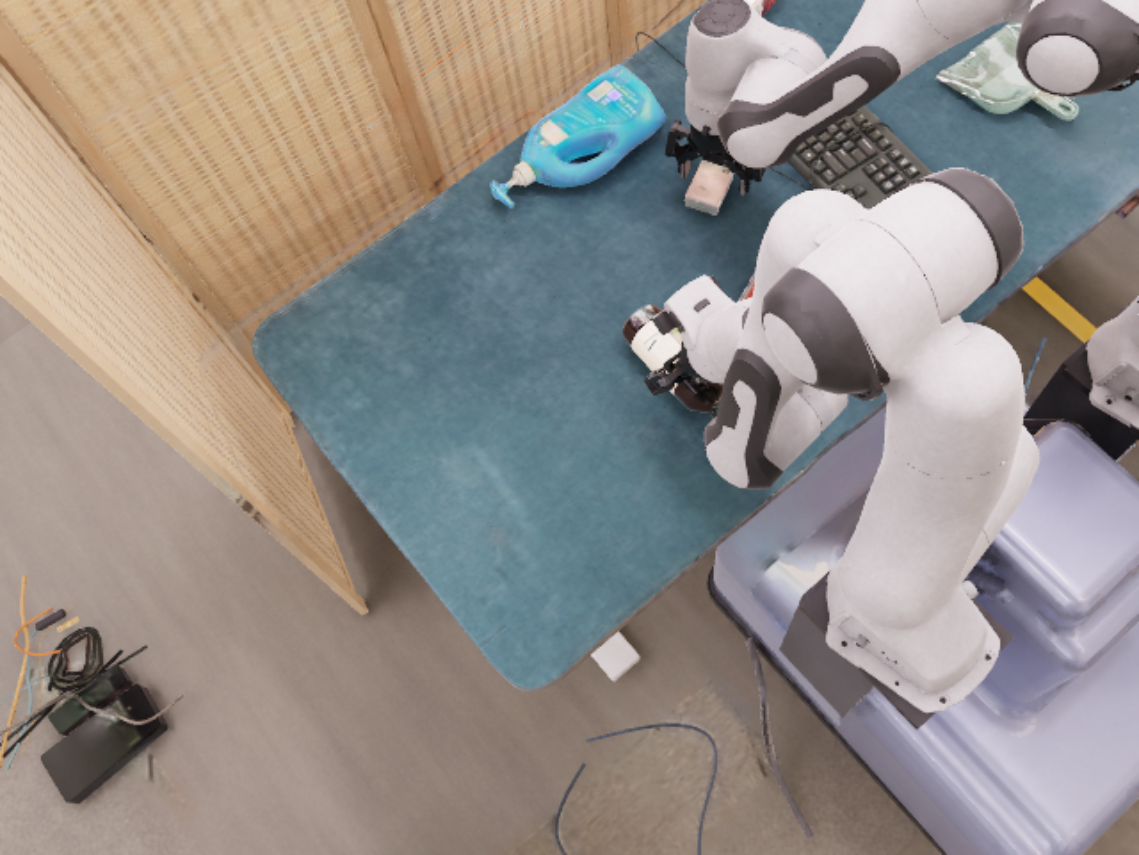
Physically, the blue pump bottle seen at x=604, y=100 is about 0.23 metres in length.
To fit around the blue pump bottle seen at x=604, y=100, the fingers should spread 0.13 metres.
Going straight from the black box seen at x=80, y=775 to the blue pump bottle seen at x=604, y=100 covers 1.61 metres.
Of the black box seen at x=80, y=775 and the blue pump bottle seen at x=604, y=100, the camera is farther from the black box.
